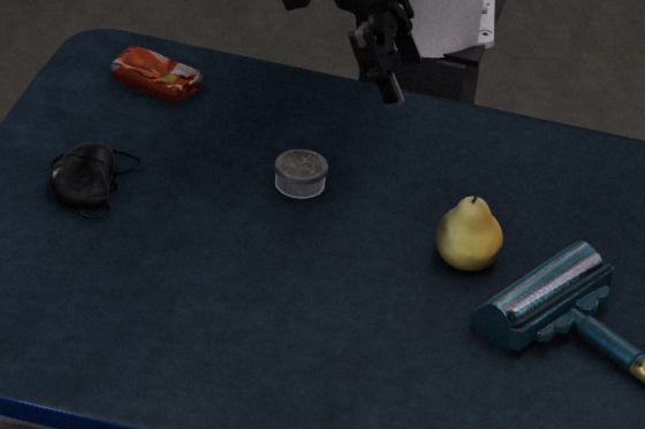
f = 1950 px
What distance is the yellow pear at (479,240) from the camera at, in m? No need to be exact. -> 2.2
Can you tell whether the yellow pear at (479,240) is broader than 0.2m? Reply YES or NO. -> NO
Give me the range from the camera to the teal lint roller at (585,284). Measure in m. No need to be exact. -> 2.2
